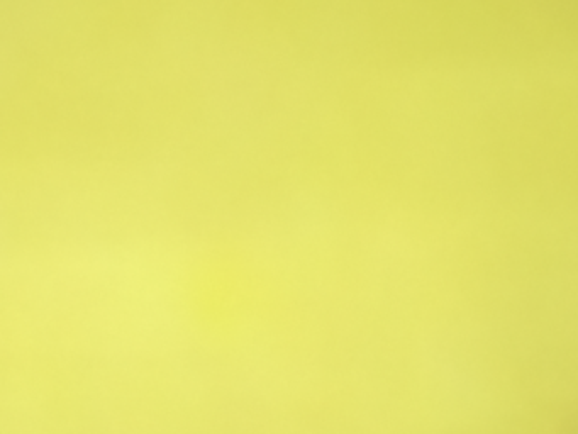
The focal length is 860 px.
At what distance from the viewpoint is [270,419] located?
94 millimetres

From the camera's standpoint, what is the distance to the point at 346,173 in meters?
0.10

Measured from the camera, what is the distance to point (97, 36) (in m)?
0.09

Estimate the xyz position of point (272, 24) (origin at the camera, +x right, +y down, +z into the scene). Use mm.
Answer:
(-2, -20, 94)

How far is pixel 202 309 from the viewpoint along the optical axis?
93 mm

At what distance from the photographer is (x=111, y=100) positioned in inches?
3.60

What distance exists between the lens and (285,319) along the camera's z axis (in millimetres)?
94

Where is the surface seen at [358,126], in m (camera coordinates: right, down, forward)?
(0.007, -0.009, 0.095)

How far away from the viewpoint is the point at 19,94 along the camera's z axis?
90 mm

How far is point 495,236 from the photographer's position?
3.80 inches

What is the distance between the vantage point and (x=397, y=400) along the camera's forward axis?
0.312 ft

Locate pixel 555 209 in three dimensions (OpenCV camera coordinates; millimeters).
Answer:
(28, 0, 97)

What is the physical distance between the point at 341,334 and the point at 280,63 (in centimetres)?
3.0
